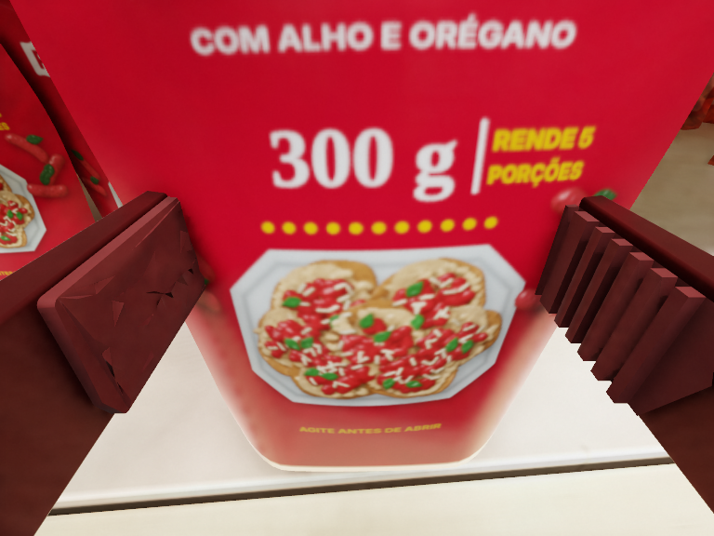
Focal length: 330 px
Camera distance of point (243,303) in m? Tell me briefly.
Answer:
0.072 metres.
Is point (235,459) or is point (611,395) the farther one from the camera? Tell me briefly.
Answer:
Point (235,459) is further away.
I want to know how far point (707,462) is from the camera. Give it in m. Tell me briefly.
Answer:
Its depth is about 0.039 metres.
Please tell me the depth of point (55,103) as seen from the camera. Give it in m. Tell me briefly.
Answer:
Looks like 0.153 metres.
